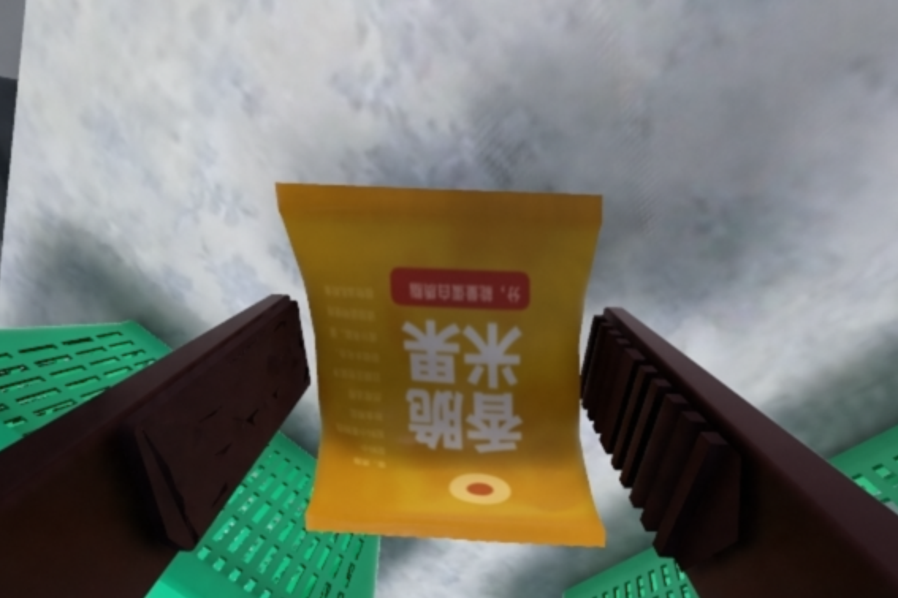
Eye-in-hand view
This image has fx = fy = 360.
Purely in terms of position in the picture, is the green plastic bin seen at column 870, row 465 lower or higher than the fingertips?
lower
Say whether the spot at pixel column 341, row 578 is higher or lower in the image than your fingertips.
lower
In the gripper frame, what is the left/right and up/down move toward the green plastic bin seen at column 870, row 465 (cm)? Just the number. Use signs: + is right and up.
[16.1, -6.6]
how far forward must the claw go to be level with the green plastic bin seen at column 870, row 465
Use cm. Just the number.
3.4
